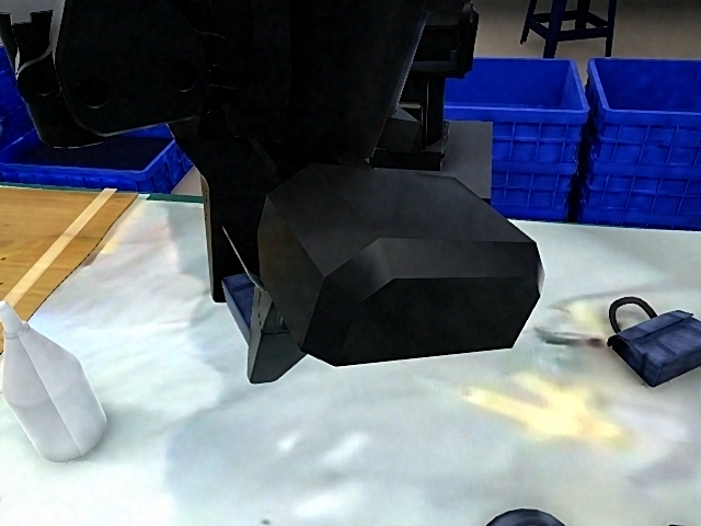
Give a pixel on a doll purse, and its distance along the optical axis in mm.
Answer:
(674, 338), 287 mm

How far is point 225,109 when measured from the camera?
0.164 m

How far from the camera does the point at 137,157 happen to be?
2017 mm

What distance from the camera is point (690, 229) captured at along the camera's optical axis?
1.504 m

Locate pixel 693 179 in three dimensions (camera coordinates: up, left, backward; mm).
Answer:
(204, -836, -1410)

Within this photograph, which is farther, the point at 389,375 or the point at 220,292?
the point at 389,375

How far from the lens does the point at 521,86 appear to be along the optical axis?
5.600 feet

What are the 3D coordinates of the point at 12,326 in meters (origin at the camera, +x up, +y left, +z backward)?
(-0.025, 0.135, -0.231)

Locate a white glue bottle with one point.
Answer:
(55, 389)

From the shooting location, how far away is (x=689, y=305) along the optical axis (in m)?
0.330

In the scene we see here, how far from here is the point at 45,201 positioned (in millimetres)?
456

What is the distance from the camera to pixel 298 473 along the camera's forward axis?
0.839 ft

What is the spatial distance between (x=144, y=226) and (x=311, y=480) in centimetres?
24.8

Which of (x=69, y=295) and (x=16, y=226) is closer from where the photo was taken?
(x=69, y=295)

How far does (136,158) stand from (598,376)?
197.1cm

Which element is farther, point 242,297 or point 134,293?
point 134,293

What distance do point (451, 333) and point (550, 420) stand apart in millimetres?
170

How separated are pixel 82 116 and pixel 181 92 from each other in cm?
2.0

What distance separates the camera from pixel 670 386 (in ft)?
0.933
